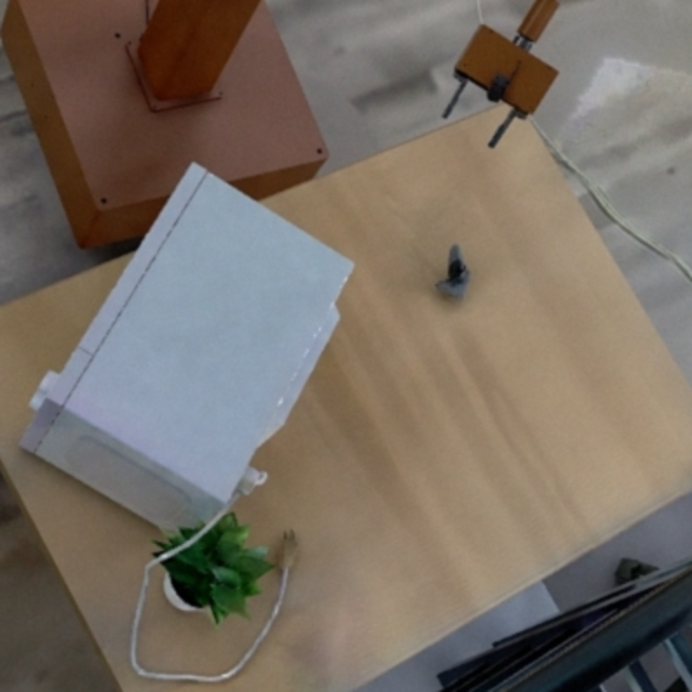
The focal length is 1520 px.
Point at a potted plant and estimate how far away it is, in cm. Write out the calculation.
Pixel: (206, 563)
Opposite edges: (180, 608), (264, 547)
Span in the image = √((264 - 180)² + (608 - 547)²) = 104 px
Real span ≈ 15.8 cm
Distance = focal length · real span / span in the image = 1520 · 15.8 / 104 = 230.9 cm
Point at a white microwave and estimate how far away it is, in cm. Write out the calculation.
Pixel: (201, 333)
Opposite edges: (108, 496), (283, 218)
Span in the image = √((283 - 108)² + (496 - 218)²) = 328 px
Real span ≈ 51.4 cm
Distance = focal length · real span / span in the image = 1520 · 51.4 / 328 = 238.2 cm
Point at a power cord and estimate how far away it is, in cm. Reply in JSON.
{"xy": [284, 556], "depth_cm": 246.2}
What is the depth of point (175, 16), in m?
3.075
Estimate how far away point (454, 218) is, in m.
2.830
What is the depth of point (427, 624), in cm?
252.9
